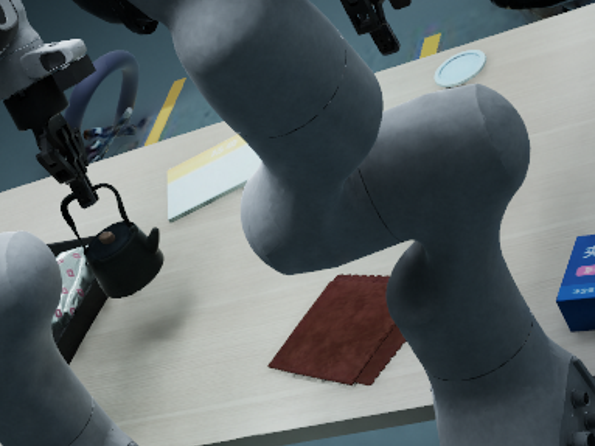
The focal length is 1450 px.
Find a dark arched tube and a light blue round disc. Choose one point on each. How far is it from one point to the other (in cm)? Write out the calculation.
Dark arched tube: at (126, 61), depth ≈ 379.2 cm
Light blue round disc: at (463, 70), depth ≈ 199.8 cm
Gap in the image plane ≈ 46.1 cm
Depth gap = 379.2 - 199.8 = 179.4 cm
Straight-line distance = sqrt(gap in the image plane^2 + depth gap^2) = sqrt(46.1^2 + 179.4^2) = 185.2 cm
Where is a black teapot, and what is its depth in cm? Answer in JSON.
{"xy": [120, 268], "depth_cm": 185.6}
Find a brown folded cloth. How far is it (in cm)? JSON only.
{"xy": [373, 370], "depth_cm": 161.4}
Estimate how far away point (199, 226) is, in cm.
207.5
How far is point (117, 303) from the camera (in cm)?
203.4
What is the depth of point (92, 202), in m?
1.870
